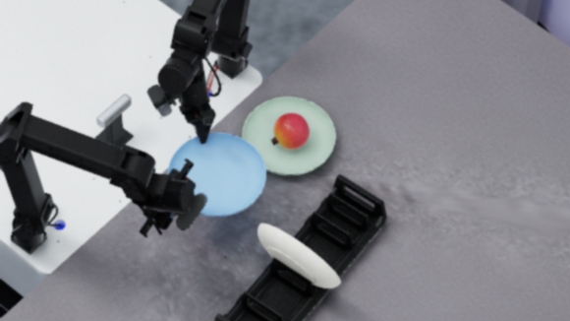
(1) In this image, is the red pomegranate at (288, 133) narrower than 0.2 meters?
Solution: Yes.
